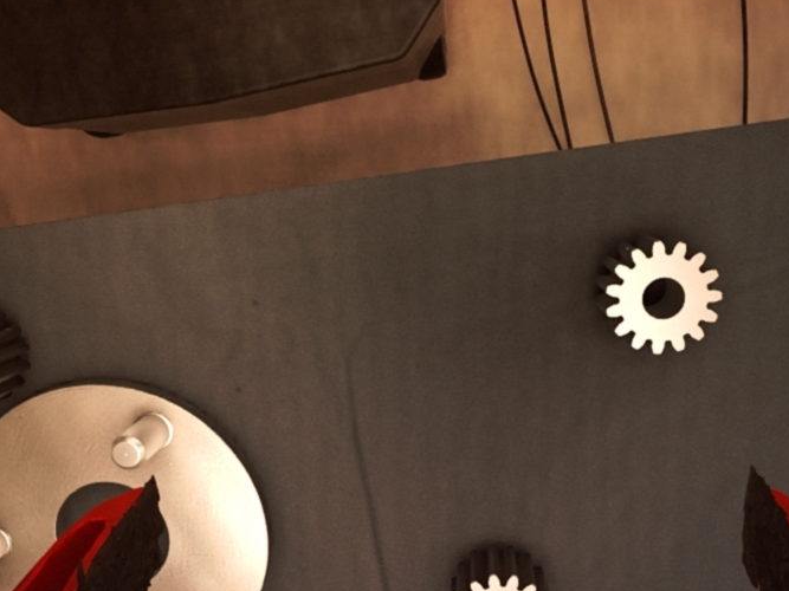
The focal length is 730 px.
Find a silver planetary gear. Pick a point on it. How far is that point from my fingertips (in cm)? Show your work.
Where the fingertips would meet: at (445, 495), depth ≈ 12.9 cm
Silver planetary gear: at (678, 272), depth ≈ 26.4 cm
Forward = object depth − fingertip depth = 26.4 − 12.9 = 13.5 cm
Right of the fingertips ≈ 8.6 cm
Down from the fingertips ≈ -5.0 cm
Straight-line distance = √(forward² + right² + down²) = √(13.5² + 8.6² + (-5.0)²) = 16.8 cm
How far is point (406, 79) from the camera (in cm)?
102.4
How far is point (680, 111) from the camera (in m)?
1.12
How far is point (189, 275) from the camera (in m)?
0.30
